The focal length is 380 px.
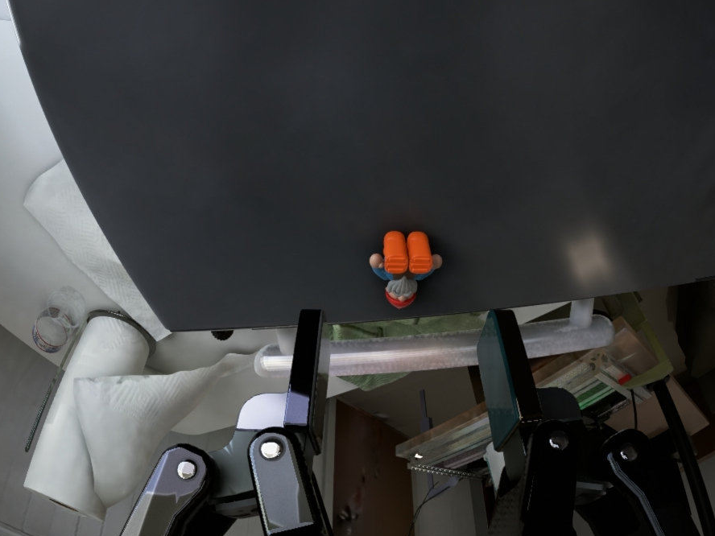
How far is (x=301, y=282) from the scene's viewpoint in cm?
15.2

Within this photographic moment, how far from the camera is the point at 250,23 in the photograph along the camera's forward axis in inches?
3.34

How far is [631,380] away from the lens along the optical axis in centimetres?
51.7

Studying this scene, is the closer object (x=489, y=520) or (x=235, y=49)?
(x=235, y=49)

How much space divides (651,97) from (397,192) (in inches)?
3.76

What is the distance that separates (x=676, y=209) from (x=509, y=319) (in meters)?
0.10

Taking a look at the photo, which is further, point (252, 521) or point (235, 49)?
point (252, 521)

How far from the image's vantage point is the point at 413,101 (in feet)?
0.33

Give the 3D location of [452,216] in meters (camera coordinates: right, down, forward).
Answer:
(0.033, -0.018, 0.128)

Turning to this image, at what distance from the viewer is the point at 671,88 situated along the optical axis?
3.41 inches

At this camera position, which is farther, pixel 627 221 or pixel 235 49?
pixel 627 221

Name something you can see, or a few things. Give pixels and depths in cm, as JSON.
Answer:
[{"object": "white paper towel roll", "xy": [102, 422], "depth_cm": 36.2}, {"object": "small toy", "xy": [415, 265], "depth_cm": 12.3}, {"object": "clear plastic bottle", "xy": [63, 319], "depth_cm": 41.7}]

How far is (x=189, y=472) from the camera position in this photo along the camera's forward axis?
0.07 meters

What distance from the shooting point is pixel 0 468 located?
62.9 cm

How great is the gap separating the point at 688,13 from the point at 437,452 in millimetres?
823

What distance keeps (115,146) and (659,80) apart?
0.18 m

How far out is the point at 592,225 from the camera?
5.06 inches

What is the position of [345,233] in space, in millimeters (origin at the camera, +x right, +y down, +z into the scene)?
(-4, -12, 134)
